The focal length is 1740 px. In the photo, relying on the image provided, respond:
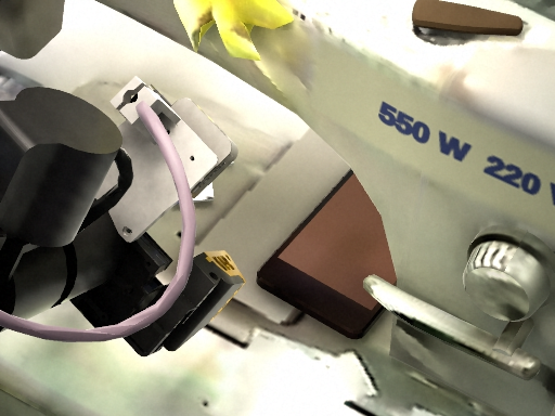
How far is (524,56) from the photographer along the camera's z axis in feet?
3.03

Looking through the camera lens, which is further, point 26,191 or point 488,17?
point 488,17

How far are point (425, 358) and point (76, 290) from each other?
24.1cm

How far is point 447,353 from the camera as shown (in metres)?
1.05

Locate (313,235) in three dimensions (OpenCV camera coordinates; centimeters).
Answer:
(2.4, 1.8, 113.4)

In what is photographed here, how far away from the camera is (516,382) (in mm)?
1031

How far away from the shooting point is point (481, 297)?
0.95 meters

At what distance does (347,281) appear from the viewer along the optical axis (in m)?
1.11

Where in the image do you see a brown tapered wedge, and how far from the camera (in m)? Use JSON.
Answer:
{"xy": [448, 14], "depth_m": 0.929}

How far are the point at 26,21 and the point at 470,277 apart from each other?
0.35 meters

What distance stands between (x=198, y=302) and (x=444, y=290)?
0.15 metres

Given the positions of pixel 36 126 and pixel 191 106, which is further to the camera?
pixel 191 106

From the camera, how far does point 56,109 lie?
2.821 ft

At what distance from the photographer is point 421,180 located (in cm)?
96.2

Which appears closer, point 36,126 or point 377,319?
point 36,126

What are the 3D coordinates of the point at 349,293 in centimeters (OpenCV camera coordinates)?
(4.6, 5.4, 110.4)

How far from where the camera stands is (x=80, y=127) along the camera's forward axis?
85.6cm

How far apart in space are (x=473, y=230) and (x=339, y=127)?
9.4cm
